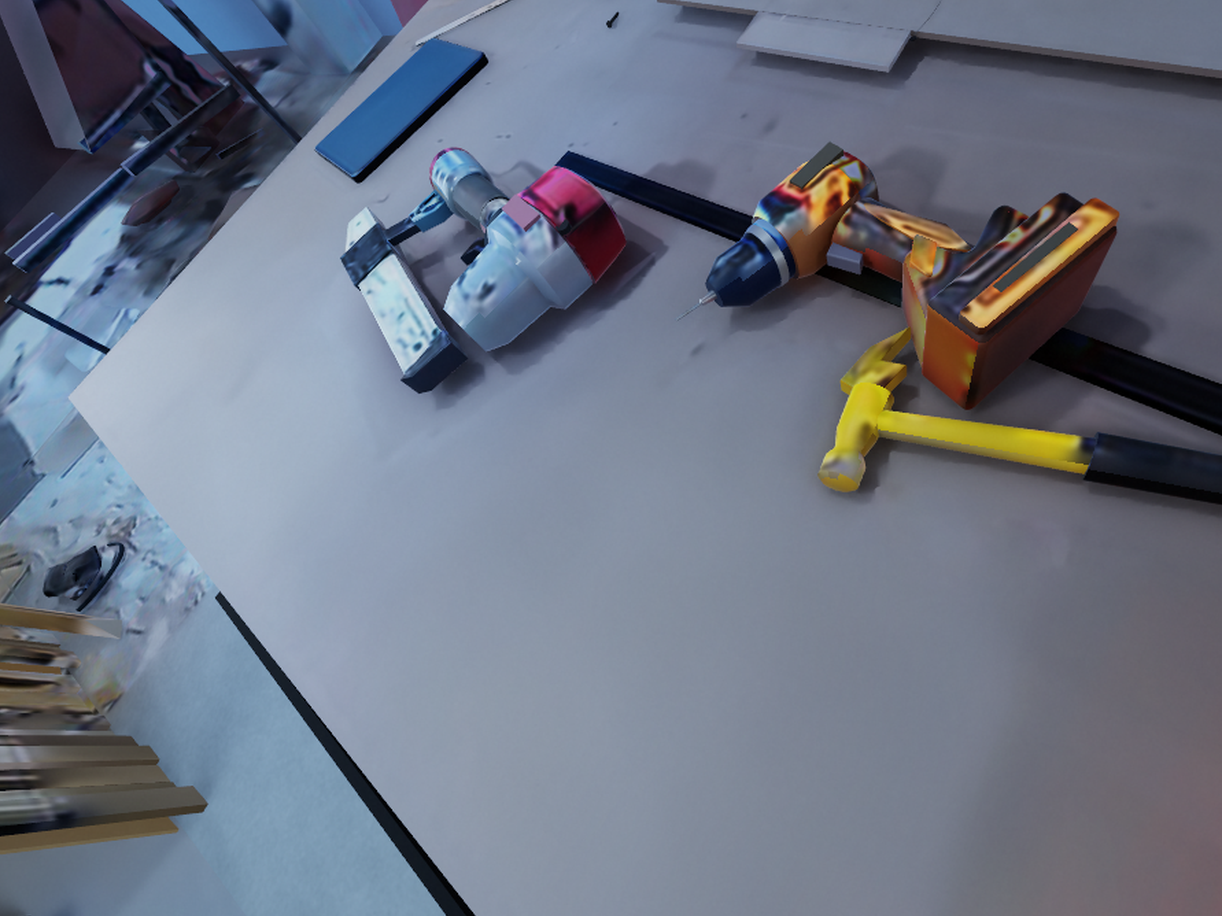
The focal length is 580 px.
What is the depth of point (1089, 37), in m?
0.450
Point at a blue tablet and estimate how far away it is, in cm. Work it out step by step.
Position in the image: (383, 124)
Edges: (335, 167), (464, 46)
Span in pixels = sqrt((464 - 335)^2 + (167 - 46)^2) = 177 px
Real span: about 26.0 cm
Distance = focal length * real span / span in pixels = 580 * 26.0 / 177 = 85.2 cm
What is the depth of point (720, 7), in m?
0.640
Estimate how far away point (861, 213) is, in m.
0.424
